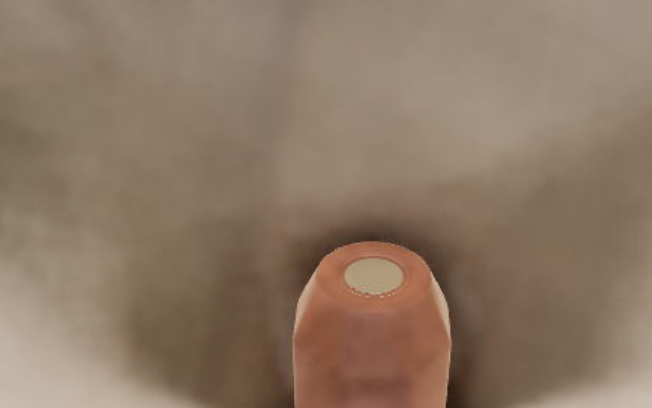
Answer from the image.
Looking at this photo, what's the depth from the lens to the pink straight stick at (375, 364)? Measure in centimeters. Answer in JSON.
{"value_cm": 9.3}
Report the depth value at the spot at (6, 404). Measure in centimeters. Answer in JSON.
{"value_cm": 12.3}
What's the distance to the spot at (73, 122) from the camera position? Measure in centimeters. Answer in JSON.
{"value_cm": 9.9}
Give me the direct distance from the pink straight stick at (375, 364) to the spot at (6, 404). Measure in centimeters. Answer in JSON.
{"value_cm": 5.7}
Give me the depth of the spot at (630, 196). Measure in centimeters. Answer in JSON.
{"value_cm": 10.0}
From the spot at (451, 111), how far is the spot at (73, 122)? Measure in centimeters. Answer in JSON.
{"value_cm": 4.1}
